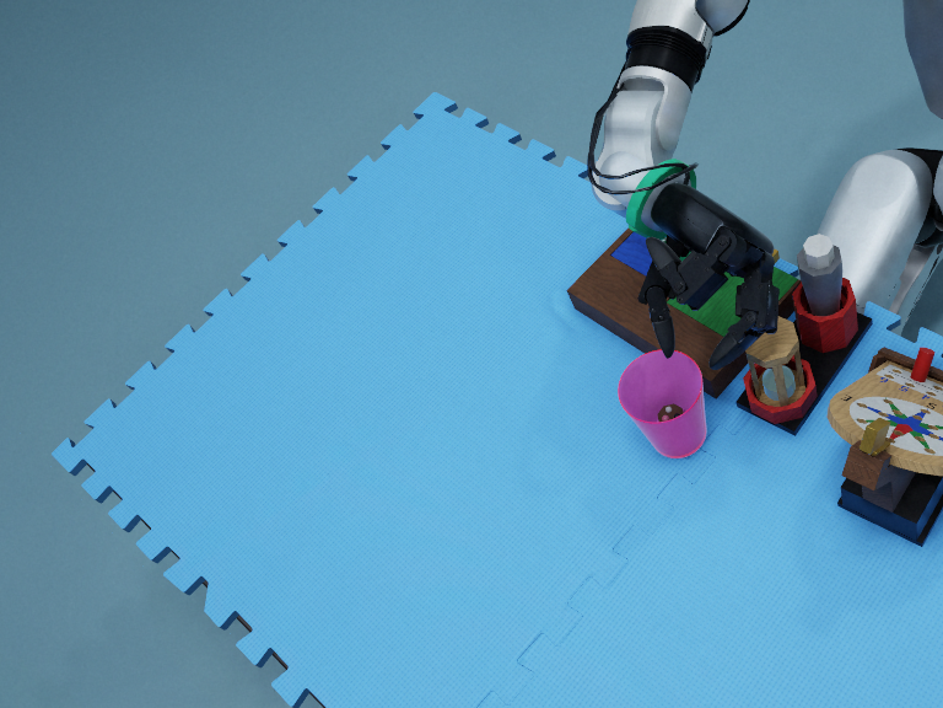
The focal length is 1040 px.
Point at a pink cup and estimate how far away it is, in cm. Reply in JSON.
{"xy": [651, 379], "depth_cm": 93.0}
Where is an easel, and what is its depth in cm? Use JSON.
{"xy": [909, 514], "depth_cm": 81.9}
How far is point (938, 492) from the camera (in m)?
0.84
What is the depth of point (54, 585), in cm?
150.4
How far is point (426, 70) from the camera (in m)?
1.96
